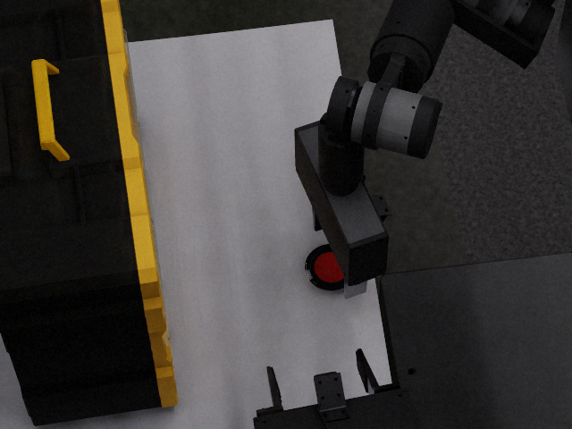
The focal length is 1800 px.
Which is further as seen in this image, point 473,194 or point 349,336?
point 473,194

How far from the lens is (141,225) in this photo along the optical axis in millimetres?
1705

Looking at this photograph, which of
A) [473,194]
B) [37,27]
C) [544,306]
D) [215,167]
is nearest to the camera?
[37,27]

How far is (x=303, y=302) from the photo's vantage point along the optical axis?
201.3 centimetres

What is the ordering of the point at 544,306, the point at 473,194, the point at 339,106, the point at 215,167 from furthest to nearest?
the point at 473,194
the point at 544,306
the point at 215,167
the point at 339,106

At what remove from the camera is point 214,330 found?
199.7 cm

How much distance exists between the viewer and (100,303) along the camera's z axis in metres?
1.707

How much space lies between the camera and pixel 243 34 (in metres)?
2.196

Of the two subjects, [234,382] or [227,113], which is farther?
[227,113]

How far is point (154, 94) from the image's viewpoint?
2.154 metres

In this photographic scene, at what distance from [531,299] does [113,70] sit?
0.810 metres

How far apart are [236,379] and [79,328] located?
288mm

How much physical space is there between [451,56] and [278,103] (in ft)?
2.876

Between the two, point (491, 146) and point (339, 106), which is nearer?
point (339, 106)

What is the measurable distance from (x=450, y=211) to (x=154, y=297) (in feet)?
3.852

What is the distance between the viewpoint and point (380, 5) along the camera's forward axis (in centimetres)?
302.0

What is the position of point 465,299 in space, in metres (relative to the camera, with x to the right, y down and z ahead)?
(0.237, 0.113, 2.382)

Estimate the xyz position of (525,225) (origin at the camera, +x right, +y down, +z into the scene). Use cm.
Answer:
(37.3, 1.7, 280.4)

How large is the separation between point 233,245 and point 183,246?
0.187 ft

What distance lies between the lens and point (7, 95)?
1.793 meters

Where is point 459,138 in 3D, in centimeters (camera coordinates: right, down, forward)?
(27.9, -12.1, 288.6)

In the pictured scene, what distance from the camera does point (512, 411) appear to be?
2.302 m

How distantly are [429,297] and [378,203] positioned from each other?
1.531ft
